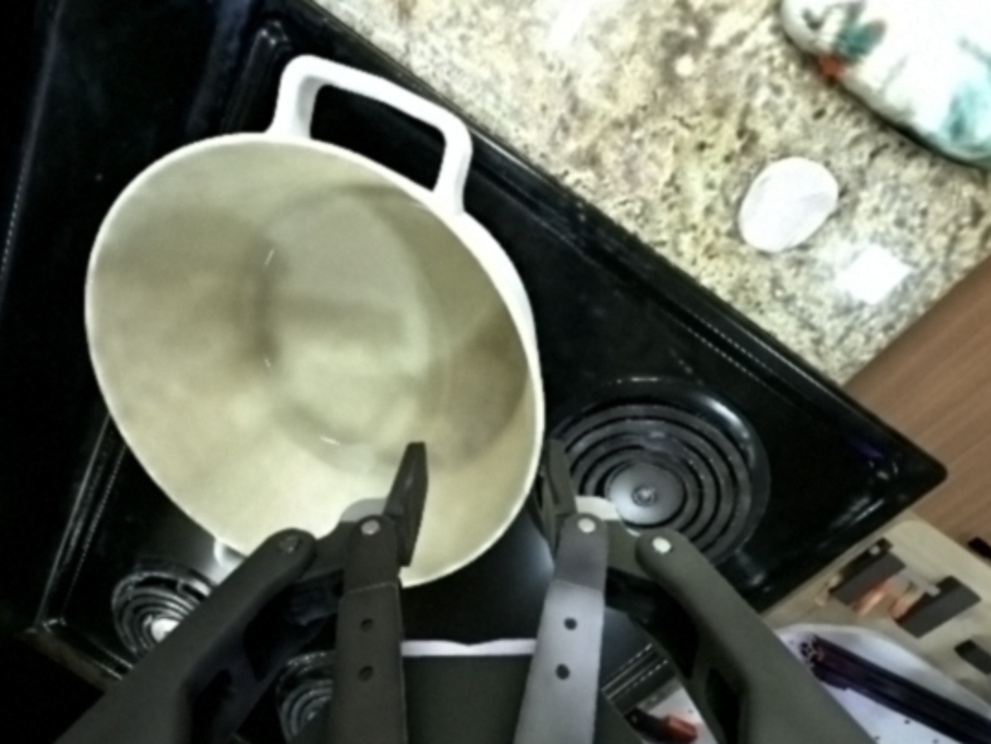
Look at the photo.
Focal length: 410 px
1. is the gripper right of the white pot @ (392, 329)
Yes.
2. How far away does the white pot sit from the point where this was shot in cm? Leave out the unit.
30.0
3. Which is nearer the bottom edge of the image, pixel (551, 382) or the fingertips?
The fingertips.
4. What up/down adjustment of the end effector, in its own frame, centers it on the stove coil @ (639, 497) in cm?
12.6 down
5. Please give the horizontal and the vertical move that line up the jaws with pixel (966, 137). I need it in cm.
29.3 right, then 12.4 up
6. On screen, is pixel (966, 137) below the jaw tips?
No.
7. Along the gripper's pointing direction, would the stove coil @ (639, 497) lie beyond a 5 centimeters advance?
Yes.
